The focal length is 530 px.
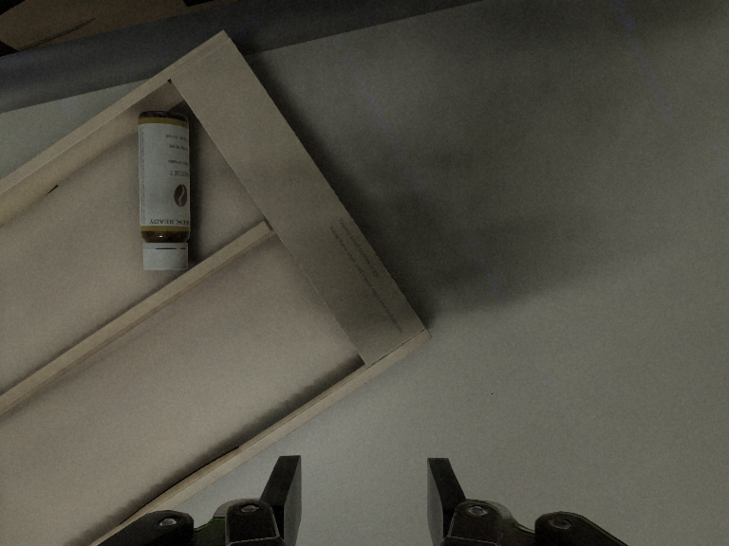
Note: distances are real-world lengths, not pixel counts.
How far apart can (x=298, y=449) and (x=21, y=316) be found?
0.546ft

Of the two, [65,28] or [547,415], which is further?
[65,28]

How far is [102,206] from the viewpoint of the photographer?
0.283 m

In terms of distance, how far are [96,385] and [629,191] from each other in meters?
0.311

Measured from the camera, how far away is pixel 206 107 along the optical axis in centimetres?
25.6

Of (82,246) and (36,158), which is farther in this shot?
(82,246)

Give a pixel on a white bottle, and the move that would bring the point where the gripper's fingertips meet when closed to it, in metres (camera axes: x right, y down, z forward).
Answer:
(162, 131), offset (-0.097, -0.140, 0.079)

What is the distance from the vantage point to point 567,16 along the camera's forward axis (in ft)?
0.937

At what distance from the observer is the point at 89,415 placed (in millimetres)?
288

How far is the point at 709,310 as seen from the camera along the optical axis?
0.972 ft

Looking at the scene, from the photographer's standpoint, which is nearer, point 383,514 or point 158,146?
point 158,146

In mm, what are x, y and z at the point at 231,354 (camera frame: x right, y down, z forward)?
(-73, 44, 289)

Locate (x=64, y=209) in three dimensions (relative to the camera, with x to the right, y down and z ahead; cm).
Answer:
(-16.0, -3.4, 28.2)

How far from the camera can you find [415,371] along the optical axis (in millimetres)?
293

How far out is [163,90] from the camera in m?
0.261

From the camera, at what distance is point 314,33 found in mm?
283

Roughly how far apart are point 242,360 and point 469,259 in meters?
0.136

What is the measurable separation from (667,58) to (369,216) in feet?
0.604
